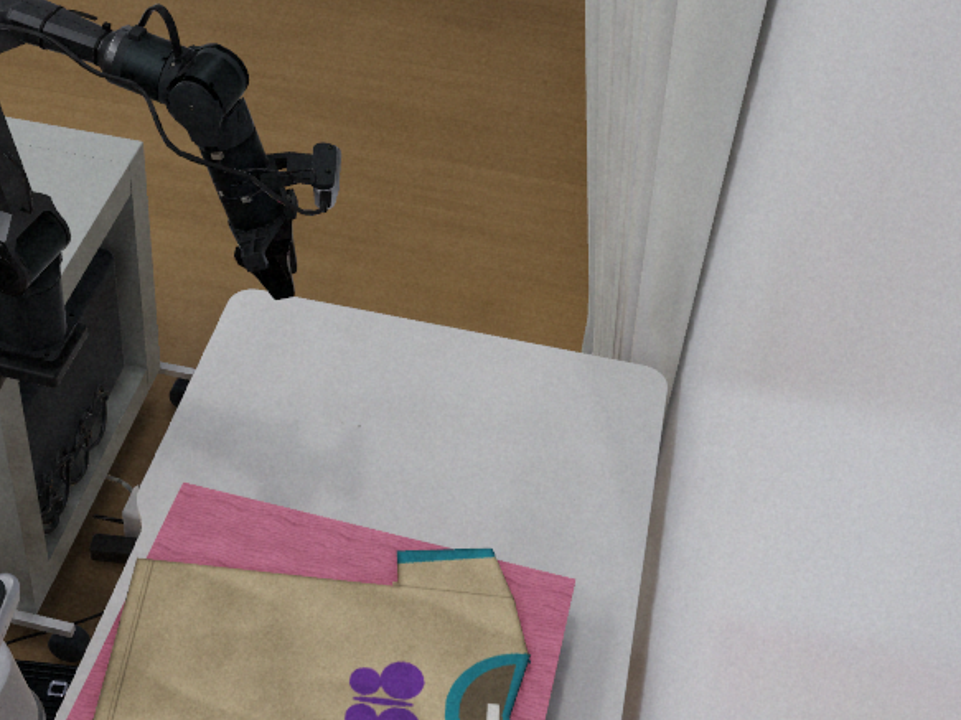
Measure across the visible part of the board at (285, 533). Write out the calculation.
Physical span ~ 29.7 cm
Opposite edges: (164, 520), (430, 550)
Apparent span = sqrt((430 - 164)**2 + (550 - 520)**2) = 268 px
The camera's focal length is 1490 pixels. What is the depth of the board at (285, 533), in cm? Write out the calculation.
Distance = focal length * physical span / apparent span = 1490 * 29.7 / 268 = 165.1 cm
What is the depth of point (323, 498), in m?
1.78
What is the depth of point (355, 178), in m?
3.46
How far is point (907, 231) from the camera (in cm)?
64.7
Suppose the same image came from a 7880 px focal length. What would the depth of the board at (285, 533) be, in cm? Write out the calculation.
Distance = focal length * physical span / apparent span = 7880 * 29.7 / 268 = 873.3 cm
